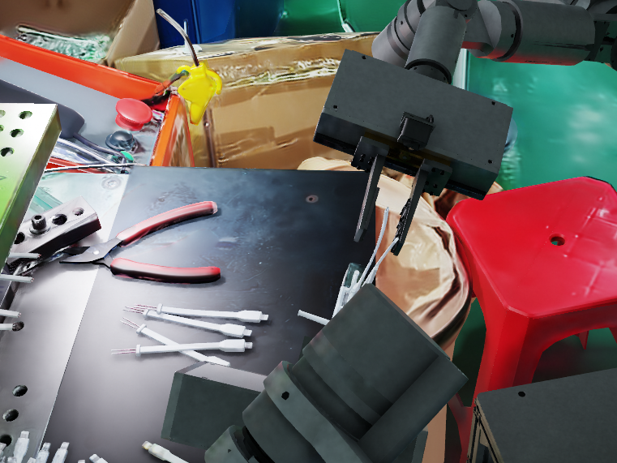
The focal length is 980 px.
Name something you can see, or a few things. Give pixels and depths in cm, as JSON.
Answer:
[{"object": "red handled pliers", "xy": [128, 236], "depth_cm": 95.1}]

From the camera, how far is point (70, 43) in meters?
1.987

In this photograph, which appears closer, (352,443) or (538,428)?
(352,443)

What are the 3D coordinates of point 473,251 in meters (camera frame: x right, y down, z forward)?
(0.249, 0.031, 1.474)

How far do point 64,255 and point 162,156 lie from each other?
21.5 cm

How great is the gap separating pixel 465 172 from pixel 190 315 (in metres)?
0.277

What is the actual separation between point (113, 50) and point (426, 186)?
101.7cm

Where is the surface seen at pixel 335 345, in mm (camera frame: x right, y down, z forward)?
(13, 53, 461)

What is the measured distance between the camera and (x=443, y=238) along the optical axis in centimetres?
148.6

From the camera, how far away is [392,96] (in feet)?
2.888

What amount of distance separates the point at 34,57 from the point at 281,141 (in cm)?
51.7

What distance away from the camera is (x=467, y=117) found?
2.901 ft

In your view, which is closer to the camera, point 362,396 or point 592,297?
point 362,396

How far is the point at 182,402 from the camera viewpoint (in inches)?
24.55

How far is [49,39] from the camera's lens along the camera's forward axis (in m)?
1.994

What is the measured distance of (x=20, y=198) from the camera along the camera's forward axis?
0.785m

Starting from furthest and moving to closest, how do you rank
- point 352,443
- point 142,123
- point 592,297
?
point 592,297, point 142,123, point 352,443

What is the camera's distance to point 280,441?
0.456 metres
